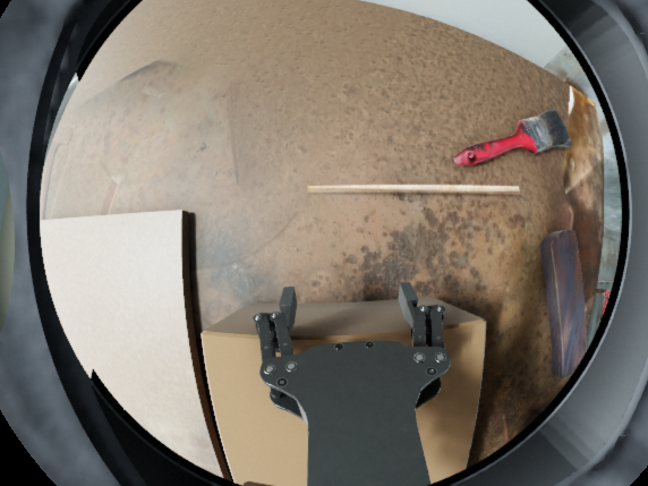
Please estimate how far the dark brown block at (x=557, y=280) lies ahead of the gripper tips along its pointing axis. Approximately 5.0 cm.
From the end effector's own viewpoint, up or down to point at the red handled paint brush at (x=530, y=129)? Up.
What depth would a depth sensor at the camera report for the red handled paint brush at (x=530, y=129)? Approximately 29.3 cm.
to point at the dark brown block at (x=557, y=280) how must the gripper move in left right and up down Right by 26.6 cm; down by 5.4 cm.
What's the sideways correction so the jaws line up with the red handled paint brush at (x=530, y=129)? Right by 25.6 cm.
